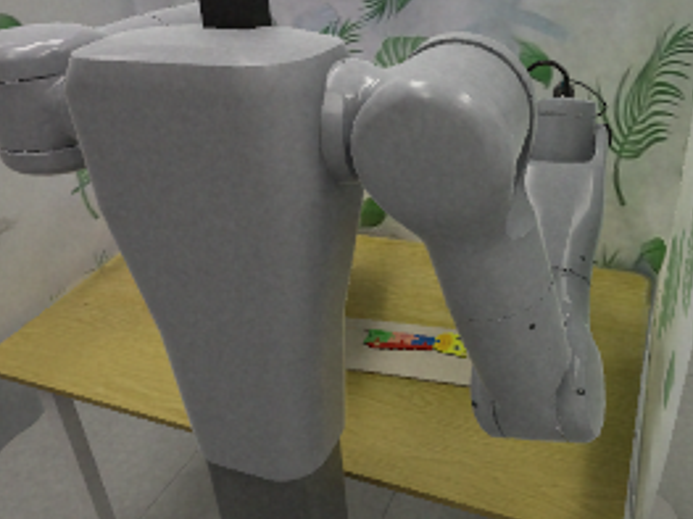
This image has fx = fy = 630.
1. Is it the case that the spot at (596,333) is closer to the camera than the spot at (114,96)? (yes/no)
no
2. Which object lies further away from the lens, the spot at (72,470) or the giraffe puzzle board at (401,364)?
the spot at (72,470)
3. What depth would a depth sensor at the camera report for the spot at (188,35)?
505 millimetres
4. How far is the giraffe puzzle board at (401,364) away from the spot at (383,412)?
103 millimetres
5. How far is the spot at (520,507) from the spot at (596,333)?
393 millimetres
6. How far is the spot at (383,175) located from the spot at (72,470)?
1085 millimetres
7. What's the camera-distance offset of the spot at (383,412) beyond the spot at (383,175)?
488 millimetres
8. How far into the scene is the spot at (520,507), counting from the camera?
759 millimetres
